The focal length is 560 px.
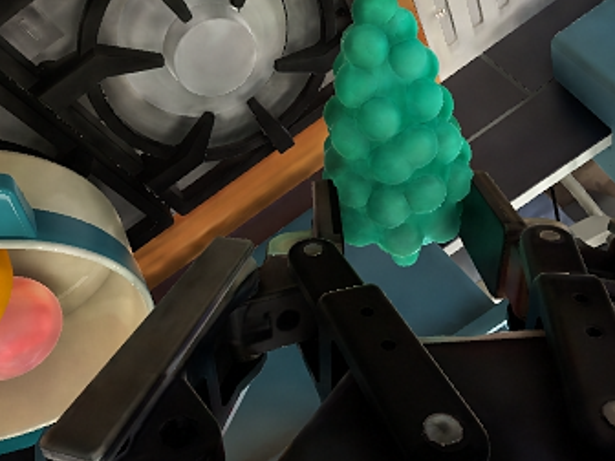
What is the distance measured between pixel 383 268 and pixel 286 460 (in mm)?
186

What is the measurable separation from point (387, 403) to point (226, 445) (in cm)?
19.1

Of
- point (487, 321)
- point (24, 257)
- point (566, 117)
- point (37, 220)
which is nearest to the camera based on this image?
point (37, 220)

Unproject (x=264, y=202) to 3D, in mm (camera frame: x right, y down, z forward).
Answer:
(-27, -18, 361)

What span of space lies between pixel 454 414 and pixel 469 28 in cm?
29.9

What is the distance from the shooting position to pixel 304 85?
290 millimetres

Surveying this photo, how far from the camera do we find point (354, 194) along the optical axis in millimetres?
156

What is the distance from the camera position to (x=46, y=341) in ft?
0.821

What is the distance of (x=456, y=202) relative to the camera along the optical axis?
16.6cm

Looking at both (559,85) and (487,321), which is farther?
(559,85)

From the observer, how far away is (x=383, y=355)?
9.0 cm

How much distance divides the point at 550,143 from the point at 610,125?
0.030 meters

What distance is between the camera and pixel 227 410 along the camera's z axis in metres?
0.119

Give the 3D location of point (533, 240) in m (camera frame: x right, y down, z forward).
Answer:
(0.051, 0.002, 0.126)

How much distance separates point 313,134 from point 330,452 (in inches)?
10.64

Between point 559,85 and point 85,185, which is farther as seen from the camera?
point 559,85

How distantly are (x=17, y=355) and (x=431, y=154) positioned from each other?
19.4 cm

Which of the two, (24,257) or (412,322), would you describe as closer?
(412,322)

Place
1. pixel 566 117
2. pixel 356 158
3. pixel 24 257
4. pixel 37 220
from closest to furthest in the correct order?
pixel 356 158, pixel 37 220, pixel 24 257, pixel 566 117

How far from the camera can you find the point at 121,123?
245 millimetres

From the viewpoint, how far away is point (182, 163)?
0.267 m

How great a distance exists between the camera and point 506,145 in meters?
0.310

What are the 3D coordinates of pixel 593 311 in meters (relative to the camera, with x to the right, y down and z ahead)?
(0.050, 0.014, 0.097)
